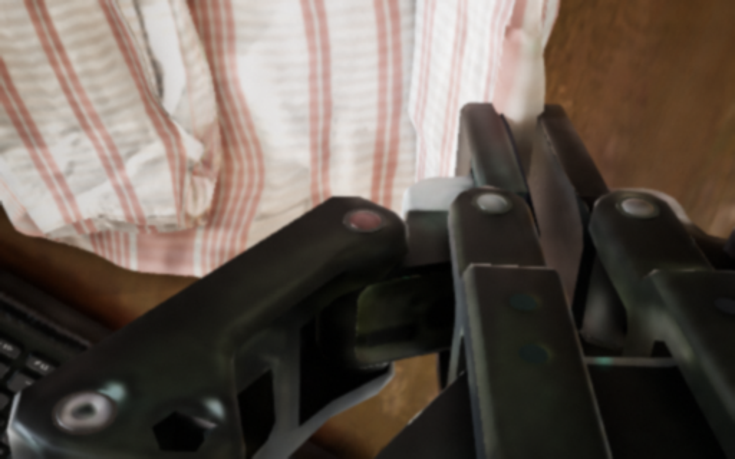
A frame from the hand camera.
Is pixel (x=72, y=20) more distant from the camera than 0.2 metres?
Yes
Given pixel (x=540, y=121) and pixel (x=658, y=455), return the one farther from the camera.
Pixel (x=540, y=121)
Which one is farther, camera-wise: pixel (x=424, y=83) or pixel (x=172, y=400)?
Pixel (x=424, y=83)
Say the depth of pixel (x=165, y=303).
~0.101 metres
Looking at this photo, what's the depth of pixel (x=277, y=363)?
~0.106 metres
